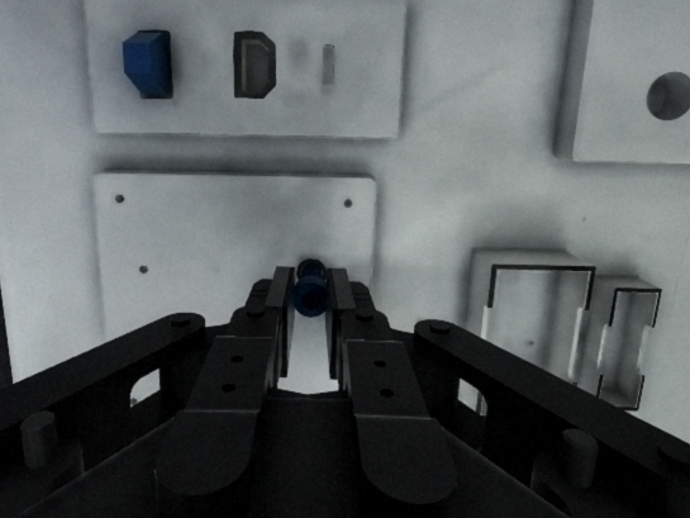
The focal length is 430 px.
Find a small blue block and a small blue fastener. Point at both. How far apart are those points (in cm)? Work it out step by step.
Small blue block: at (142, 47), depth: about 14.4 cm
Small blue fastener: at (312, 279), depth: about 15.3 cm
Gap in the image plane: about 9.7 cm
Depth gap = 15.3 - 14.4 = 0.9 cm
Total distance = sqrt(gap in the image plane^2 + depth gap^2) = sqrt(9.7^2 + 0.9^2) = 9.7 cm
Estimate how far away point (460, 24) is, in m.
0.164
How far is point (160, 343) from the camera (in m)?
0.098
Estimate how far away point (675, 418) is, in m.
0.196
